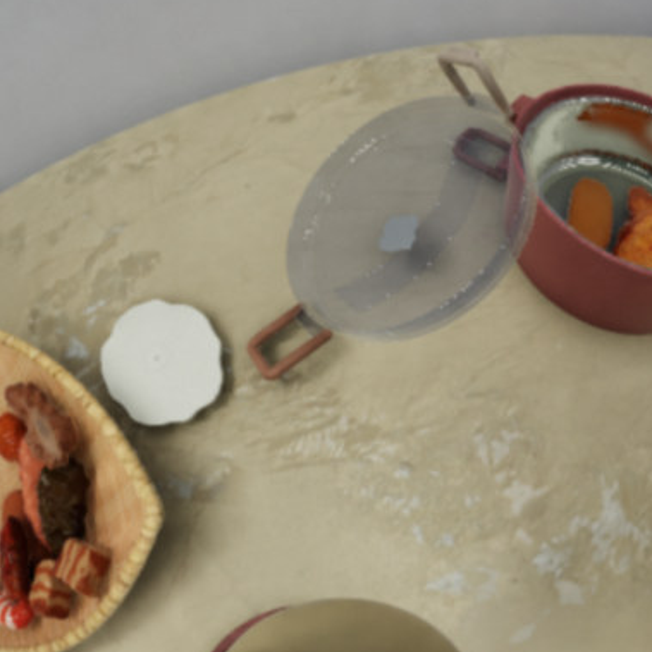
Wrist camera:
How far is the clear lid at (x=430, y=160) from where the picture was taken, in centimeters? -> 24.6 cm or so.
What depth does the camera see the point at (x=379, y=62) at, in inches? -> Its depth is about 14.5 in.
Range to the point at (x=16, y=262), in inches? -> Estimated at 14.3 in.
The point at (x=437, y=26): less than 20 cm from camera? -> no
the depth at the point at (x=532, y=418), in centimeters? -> 21.4 cm from the camera.
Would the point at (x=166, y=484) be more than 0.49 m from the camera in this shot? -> no
